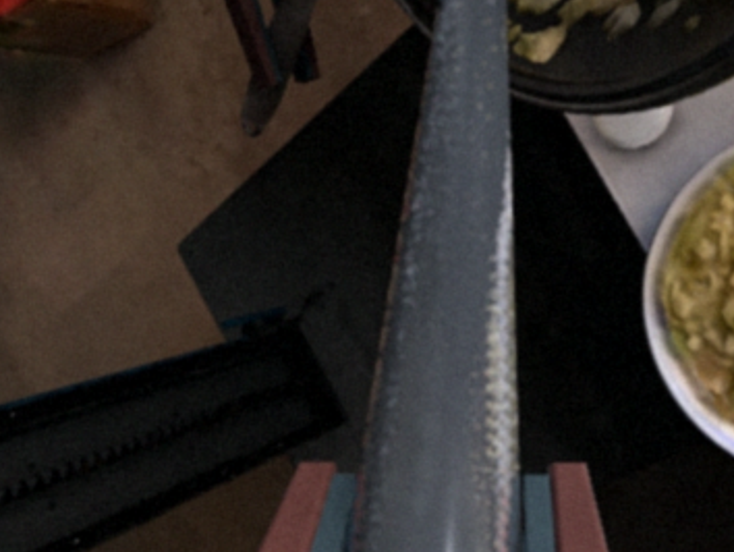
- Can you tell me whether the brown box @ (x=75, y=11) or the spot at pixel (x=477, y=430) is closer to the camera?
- The spot at pixel (x=477, y=430)
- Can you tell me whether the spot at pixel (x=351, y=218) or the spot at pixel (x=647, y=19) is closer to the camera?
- The spot at pixel (x=647, y=19)
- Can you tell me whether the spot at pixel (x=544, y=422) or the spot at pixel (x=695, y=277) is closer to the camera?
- The spot at pixel (x=695, y=277)
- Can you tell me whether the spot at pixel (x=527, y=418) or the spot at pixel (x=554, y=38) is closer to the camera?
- The spot at pixel (x=554, y=38)
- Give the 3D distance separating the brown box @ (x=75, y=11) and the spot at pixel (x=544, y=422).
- About 122.4 cm
